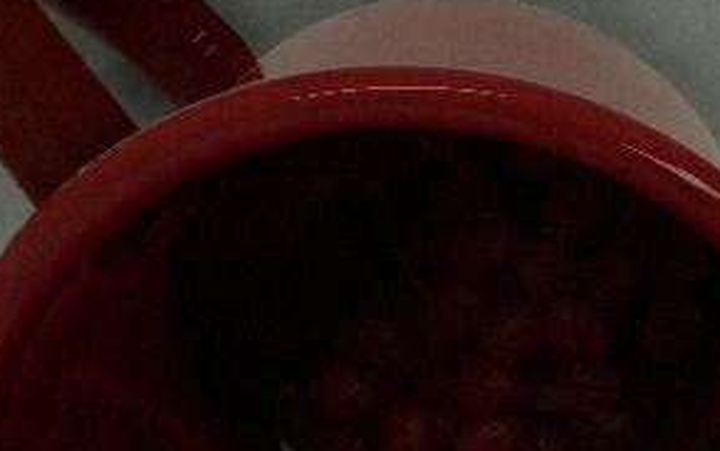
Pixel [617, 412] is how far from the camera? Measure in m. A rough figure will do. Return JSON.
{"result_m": 0.22}

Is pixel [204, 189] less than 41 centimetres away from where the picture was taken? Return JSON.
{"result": true}

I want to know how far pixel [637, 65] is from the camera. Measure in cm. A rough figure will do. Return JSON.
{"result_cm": 20}

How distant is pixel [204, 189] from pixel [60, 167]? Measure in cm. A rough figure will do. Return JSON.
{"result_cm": 7}

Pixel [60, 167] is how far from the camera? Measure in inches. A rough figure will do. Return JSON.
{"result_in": 6}

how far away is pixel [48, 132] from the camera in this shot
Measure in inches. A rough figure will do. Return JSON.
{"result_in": 6}

